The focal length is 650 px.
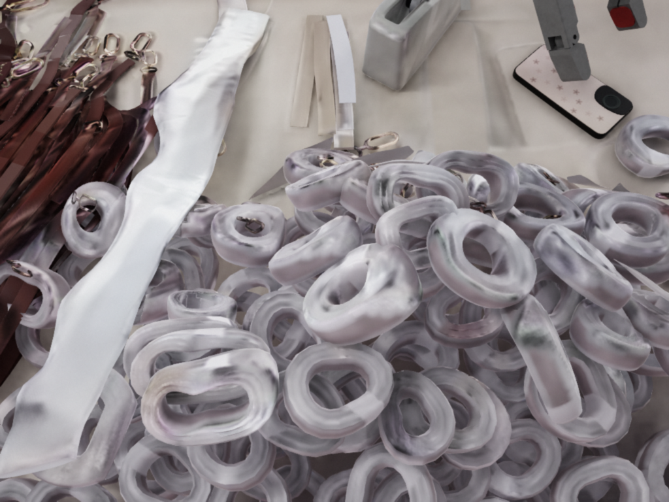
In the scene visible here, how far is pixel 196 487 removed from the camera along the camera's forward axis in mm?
594

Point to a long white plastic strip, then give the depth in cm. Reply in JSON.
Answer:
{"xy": [85, 309], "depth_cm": 67.6}

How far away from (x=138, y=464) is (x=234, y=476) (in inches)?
4.00

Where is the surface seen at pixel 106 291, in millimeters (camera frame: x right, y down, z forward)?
(-239, 43, 684)

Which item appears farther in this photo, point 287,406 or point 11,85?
point 11,85

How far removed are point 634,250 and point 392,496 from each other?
13.30 inches

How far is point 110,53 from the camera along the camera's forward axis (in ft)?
3.100

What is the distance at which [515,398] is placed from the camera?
0.689 metres

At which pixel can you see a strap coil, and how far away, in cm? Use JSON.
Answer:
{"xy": [590, 336], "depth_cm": 58.4}

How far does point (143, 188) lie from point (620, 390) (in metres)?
0.557

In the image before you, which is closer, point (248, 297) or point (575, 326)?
point (575, 326)

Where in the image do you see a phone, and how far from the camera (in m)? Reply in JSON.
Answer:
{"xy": [590, 100], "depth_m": 0.891}

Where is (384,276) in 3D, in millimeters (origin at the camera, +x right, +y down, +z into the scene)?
(41, 21, 542)

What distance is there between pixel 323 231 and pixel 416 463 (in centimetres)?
22.2

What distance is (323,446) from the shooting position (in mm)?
550

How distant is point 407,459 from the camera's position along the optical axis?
0.541 meters

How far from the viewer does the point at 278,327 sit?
2.262 ft

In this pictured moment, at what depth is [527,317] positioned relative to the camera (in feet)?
1.815

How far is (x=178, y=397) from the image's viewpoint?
0.564 m
